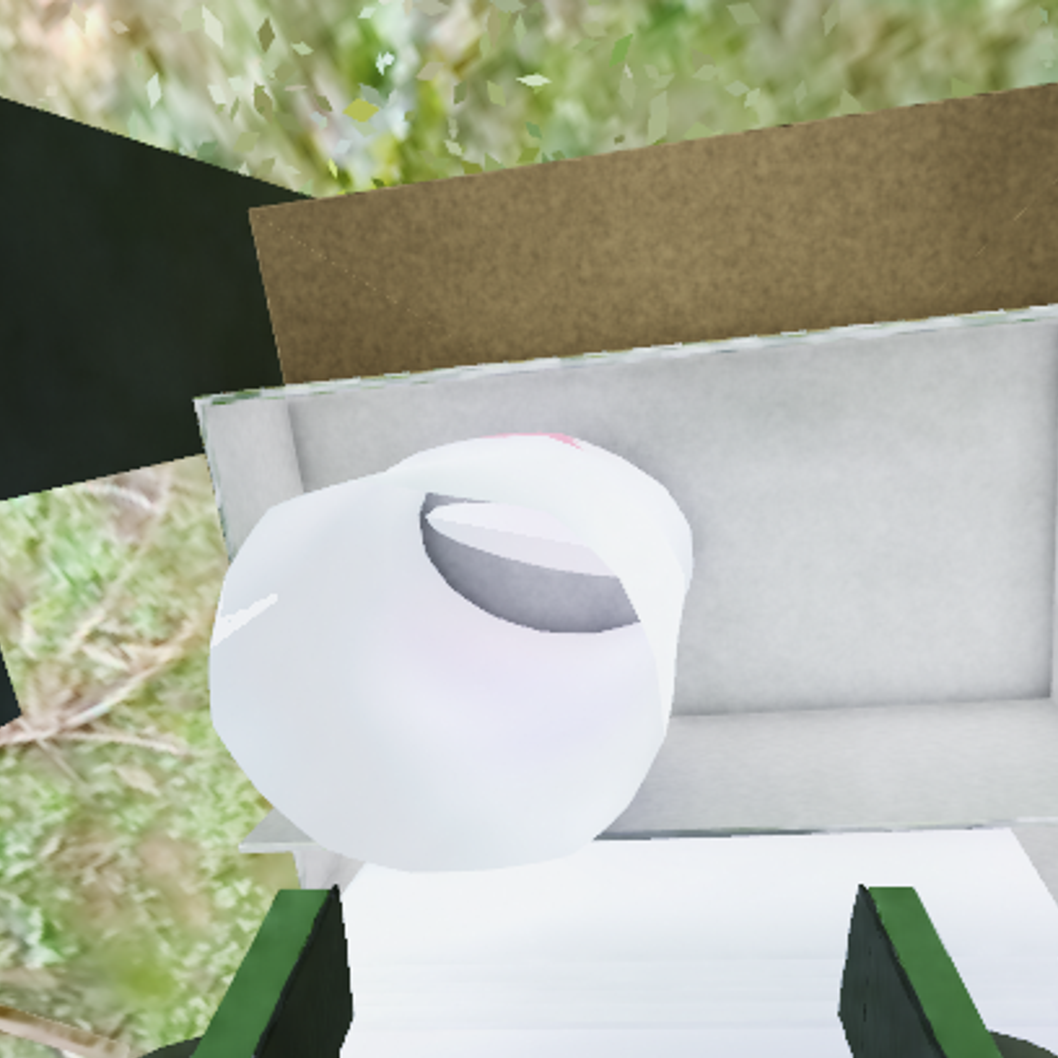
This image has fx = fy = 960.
<question>How much jaw opening does the white paper bag at (517,776) require?</question>
<answer>I'd put it at 10.2 centimetres.</answer>
<question>How far does the camera sit from the thin brown stick at (86,1048)?</question>
<answer>Somewhere near 106.6 centimetres.</answer>
<question>Work out how far the white paper bag at (517,776) is from the thin brown stick at (86,1048).</question>
<answer>It's about 107.2 centimetres.</answer>
